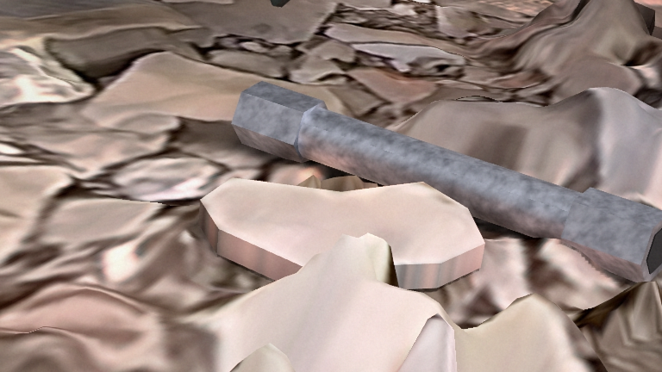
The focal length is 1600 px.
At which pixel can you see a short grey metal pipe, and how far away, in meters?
(262, 120), 0.450 meters

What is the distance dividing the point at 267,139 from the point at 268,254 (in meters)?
0.086

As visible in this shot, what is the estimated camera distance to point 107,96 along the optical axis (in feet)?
1.599

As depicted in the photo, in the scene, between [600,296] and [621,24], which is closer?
[600,296]

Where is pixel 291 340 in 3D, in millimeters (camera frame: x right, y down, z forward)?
(-8, 32, 337)

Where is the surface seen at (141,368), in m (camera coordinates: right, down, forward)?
(-0.039, 0.037, 0.330)

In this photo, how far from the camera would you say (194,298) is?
36.3 centimetres

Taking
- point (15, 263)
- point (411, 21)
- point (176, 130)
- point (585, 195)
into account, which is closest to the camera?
point (15, 263)

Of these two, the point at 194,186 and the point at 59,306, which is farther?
the point at 194,186

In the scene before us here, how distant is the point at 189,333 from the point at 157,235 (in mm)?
47

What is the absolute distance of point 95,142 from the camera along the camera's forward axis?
453 millimetres

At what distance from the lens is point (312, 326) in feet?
1.102

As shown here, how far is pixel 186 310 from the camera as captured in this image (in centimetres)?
35.7

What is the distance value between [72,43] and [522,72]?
15.2 cm

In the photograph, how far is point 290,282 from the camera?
13.60 inches

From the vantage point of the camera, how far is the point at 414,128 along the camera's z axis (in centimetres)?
47.1

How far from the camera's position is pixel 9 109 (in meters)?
0.469

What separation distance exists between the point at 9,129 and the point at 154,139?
0.041m
